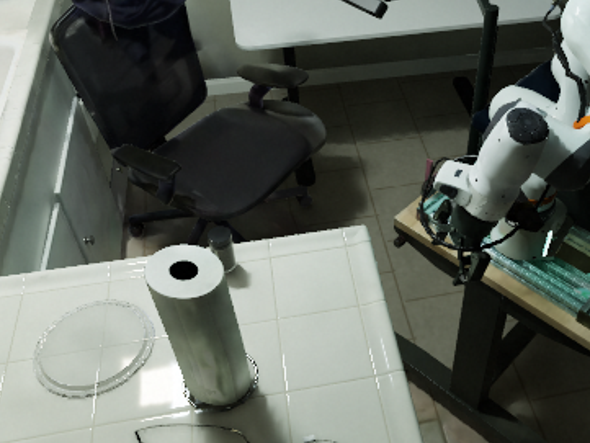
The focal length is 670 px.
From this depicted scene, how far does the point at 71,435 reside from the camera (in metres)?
1.139

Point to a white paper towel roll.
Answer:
[200, 327]

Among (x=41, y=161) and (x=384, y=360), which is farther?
(x=41, y=161)

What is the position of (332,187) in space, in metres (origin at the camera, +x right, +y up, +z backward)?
(0.166, 0.147, -2.862)

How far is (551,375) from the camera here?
2135 millimetres

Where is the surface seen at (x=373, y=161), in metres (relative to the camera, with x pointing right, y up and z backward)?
(0.354, 0.269, -2.961)

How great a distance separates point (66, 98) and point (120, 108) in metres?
0.158

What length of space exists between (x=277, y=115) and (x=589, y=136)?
5.073 ft

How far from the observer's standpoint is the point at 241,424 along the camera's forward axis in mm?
1120

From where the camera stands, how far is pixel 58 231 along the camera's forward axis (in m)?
1.902

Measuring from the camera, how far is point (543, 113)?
1.027m

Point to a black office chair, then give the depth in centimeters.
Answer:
(250, 165), 224.9 centimeters

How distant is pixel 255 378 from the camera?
1.174 m

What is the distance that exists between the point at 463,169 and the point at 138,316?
646 millimetres

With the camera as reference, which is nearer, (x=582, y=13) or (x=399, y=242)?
(x=582, y=13)

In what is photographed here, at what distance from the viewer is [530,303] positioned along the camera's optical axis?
147.3 centimetres

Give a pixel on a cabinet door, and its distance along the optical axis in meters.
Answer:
[87,190], 2.244 meters

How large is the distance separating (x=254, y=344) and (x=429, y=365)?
0.998 meters

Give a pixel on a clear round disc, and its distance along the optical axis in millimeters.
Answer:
(62, 363), 1222 millimeters

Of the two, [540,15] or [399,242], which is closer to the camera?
[399,242]

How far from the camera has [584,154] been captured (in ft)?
3.243
